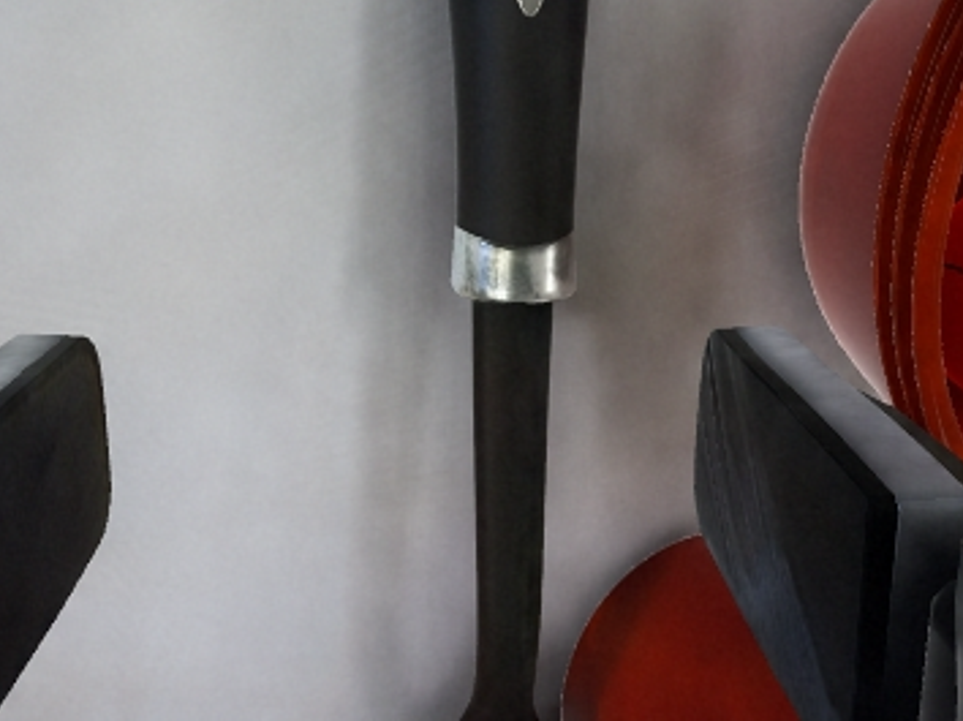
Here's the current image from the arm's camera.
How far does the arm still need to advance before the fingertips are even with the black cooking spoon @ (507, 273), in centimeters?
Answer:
8cm
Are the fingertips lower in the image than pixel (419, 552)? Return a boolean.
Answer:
False
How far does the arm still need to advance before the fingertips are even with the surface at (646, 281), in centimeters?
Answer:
13cm
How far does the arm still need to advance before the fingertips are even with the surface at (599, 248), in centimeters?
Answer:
12cm
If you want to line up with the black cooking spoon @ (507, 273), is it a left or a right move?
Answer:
Right
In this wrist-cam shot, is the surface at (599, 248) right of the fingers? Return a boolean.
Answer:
True
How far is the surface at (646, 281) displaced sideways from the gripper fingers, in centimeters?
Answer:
Right 5cm
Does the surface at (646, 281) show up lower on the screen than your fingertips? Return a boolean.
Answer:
False
